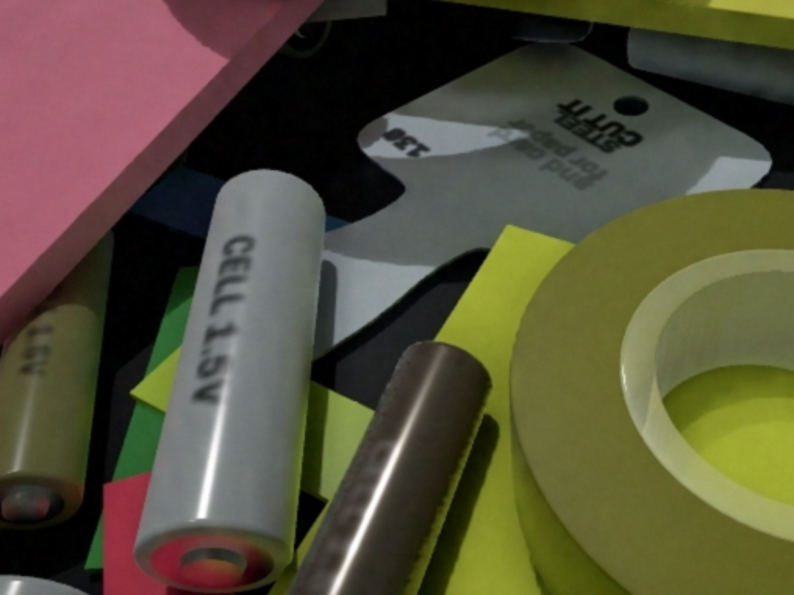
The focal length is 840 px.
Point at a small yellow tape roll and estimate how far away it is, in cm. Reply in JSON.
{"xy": [735, 578], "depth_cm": 6.2}
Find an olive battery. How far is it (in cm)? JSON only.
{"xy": [22, 472], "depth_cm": 8.3}
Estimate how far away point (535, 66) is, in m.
0.15
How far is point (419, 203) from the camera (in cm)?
12.4
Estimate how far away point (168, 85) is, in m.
0.11
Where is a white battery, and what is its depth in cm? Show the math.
Pixel: (224, 367)
Opposite edges: (176, 367), (307, 398)
Span in pixels = sqrt((307 - 176)^2 + (398 - 367)^2) = 135 px
Real span ≈ 1.4 cm
Depth = focal length * real span / span in pixels = 840 * 1.4 / 135 = 8.7 cm
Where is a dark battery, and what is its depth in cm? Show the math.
Pixel: (404, 494)
Opposite edges: (317, 529), (421, 580)
Span in pixels = sqrt((421 - 317)^2 + (580 - 529)^2) = 116 px
Real span ≈ 1.0 cm
Depth = focal length * real span / span in pixels = 840 * 1.0 / 116 = 7.2 cm
